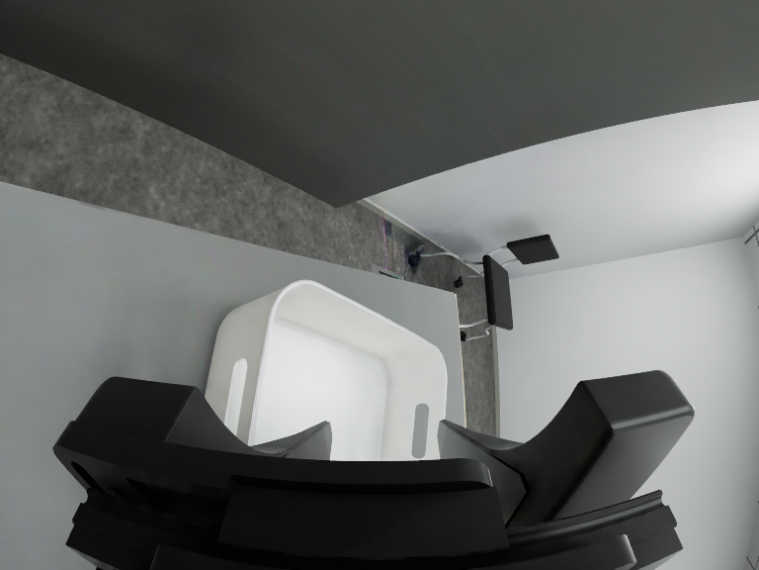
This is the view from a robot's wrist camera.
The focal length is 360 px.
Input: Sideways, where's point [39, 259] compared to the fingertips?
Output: Just about 24.1 centimeters to the left.
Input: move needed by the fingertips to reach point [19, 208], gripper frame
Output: 25.6 centimeters to the left, 9.9 centimeters up and 6.4 centimeters forward in the gripper frame.
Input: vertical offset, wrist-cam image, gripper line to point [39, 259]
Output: Nudge it 6.1 centimeters up.
